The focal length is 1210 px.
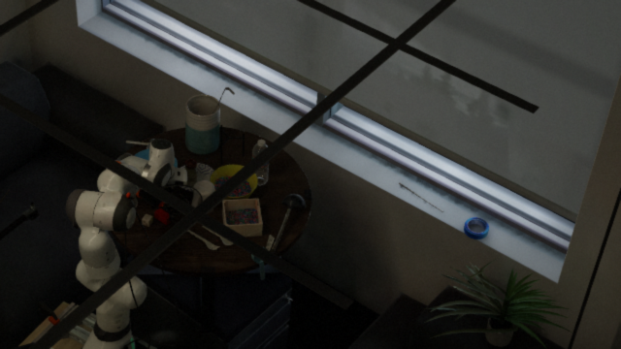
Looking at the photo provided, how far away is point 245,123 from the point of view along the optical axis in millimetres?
5148

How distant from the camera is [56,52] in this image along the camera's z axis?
572.9 cm

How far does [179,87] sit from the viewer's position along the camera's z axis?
208.53 inches

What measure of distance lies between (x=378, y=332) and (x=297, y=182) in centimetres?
77.1

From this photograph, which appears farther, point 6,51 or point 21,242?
point 6,51

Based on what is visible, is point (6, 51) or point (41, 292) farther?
point (6, 51)

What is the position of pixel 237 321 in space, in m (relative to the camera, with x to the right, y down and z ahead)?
(-0.278, 0.558, 4.604)

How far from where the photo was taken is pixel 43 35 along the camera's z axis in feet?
18.759

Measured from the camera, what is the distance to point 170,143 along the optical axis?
4.130 meters

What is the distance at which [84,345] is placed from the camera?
4.105 metres

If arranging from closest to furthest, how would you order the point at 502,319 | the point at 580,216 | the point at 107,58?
the point at 580,216
the point at 502,319
the point at 107,58

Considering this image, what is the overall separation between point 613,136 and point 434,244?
3.484ft

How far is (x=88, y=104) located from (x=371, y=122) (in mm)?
1330

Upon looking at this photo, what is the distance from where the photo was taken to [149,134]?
5.423m

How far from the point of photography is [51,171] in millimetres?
5453

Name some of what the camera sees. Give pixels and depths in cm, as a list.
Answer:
- potted plant (497, 321): 460.4 cm
- ladle (291, 202): 439.1 cm
- wooden box (247, 231): 432.4 cm
- blue tape roll (469, 233): 466.9 cm

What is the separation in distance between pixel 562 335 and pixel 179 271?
152.5 cm

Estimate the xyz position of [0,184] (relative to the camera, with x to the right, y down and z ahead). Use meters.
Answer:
(-1.376, 0.045, 5.388)
